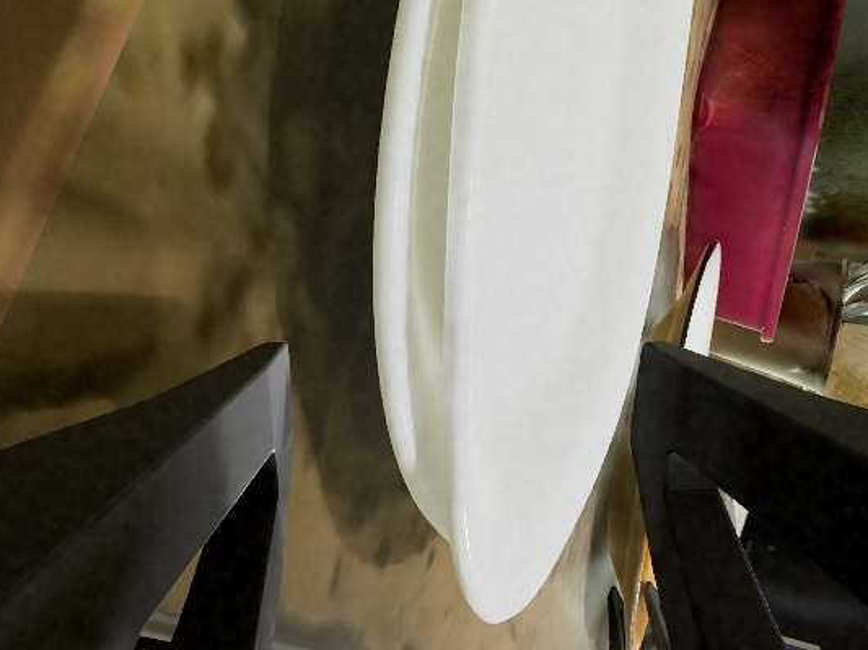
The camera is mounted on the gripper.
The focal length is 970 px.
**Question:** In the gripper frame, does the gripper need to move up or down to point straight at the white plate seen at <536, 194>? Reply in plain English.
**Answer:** Move down.

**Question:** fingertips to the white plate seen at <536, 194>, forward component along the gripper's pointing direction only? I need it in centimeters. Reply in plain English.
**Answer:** That'd be 10.3 centimeters.

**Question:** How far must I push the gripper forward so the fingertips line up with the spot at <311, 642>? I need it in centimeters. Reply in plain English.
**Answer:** Roughly 2.7 centimeters ahead of the tips.

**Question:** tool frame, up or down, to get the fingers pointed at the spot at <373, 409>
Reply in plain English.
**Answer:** Move down.

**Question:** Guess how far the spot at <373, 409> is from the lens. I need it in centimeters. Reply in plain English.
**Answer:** Maybe 18.3 centimeters.

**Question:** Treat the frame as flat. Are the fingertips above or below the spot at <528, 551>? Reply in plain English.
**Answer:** The fingertips appear above the spot at <528, 551> in the frame.

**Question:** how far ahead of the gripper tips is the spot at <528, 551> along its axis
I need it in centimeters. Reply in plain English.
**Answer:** About 6.7 centimeters along the axis.

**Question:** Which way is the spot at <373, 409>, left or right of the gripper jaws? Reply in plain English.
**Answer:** Left, no doubt.

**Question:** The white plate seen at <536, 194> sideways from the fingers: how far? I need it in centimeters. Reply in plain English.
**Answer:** From here, 2.2 centimeters right.

